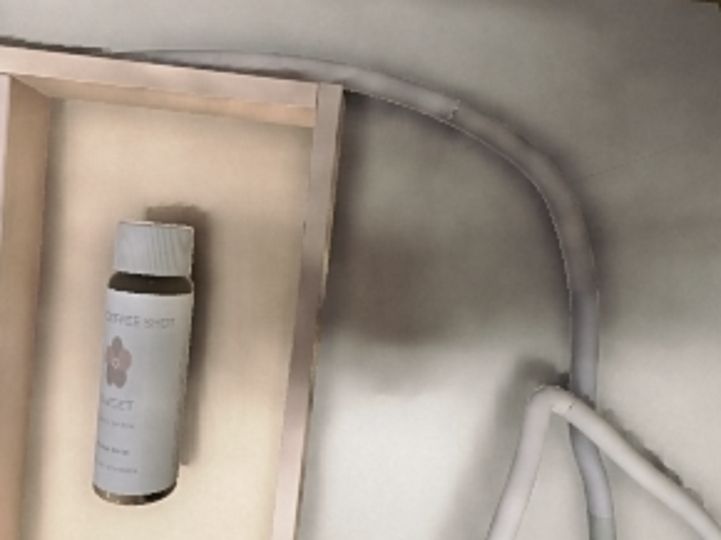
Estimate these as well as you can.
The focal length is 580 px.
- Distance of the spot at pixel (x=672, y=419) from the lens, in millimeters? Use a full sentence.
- Measured from the camera, the spot at pixel (x=672, y=419) is 202 millimeters away.
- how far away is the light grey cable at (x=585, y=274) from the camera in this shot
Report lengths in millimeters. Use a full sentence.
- Seen from the camera, the light grey cable at (x=585, y=274) lies at a depth of 186 millimeters.
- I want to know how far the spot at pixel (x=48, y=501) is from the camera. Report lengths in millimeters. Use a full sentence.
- Measured from the camera, the spot at pixel (x=48, y=501) is 177 millimeters away.
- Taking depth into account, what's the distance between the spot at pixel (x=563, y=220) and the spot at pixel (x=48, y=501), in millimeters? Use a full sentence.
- distance from the spot at pixel (x=563, y=220) to the spot at pixel (x=48, y=501) is roughly 183 millimeters
